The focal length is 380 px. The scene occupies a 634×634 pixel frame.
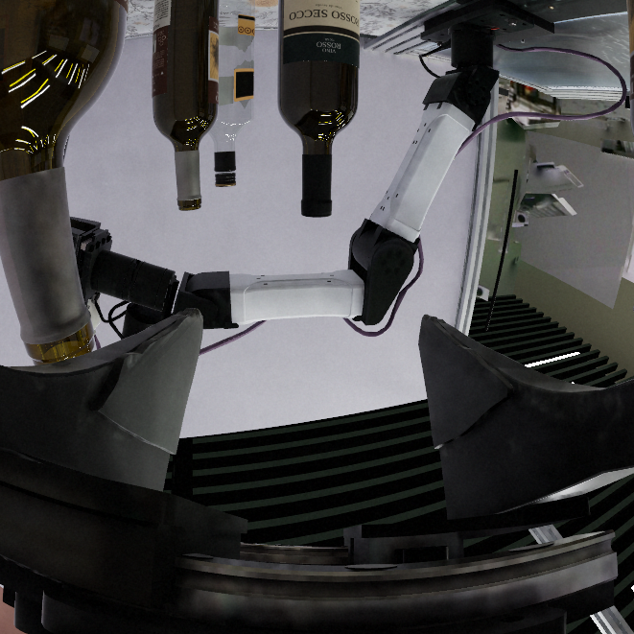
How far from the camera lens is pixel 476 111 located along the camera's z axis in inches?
16.70

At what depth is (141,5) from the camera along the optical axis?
34.3 cm

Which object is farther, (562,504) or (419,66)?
(419,66)

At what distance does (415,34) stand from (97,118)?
24.30 inches

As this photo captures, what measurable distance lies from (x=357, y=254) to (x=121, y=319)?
1.840 feet

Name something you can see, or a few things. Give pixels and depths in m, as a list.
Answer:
- olive green wine bottle [35, 11]: 0.052 m
- dark wine bottle [196, 19]: 0.288 m

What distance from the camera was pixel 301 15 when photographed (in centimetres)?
24.2

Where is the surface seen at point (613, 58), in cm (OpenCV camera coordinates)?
(48.0, -42.0, 36.7)

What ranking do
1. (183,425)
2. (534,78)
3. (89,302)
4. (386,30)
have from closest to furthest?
(89,302) < (386,30) < (534,78) < (183,425)

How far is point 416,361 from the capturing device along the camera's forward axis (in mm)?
1039

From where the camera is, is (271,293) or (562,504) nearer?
(562,504)

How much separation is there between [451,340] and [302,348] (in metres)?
0.811

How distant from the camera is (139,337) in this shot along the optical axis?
0.103 m

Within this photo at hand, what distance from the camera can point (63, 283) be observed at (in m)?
0.106

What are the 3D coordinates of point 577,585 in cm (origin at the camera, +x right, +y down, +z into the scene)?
(2.9, 2.9, 2.7)

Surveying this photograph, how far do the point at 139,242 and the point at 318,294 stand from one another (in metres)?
0.445

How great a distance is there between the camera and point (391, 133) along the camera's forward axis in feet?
2.459

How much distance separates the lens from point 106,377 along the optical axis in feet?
0.260
